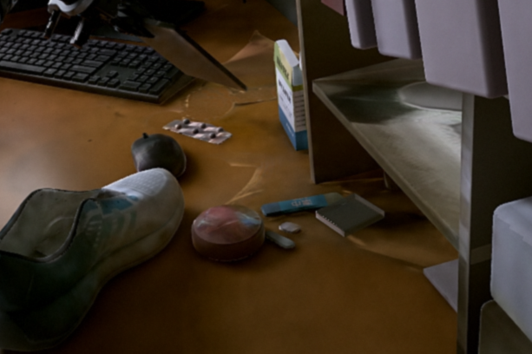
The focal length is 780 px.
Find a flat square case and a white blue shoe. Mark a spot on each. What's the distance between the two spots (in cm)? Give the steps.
Flat square case: pixel (347, 208), depth ≈ 84.1 cm
White blue shoe: pixel (68, 232), depth ≈ 80.1 cm
Gap in the image plane ≈ 29.3 cm
Depth gap = 84.1 − 80.1 = 4.0 cm
Distance = √(gap in the image plane² + depth gap²) = √(29.3² + 4.0²) = 29.6 cm
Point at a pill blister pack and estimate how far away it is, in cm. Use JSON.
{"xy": [206, 129], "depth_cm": 106.0}
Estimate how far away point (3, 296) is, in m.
0.684
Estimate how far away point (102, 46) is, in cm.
130.8
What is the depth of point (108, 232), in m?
0.751
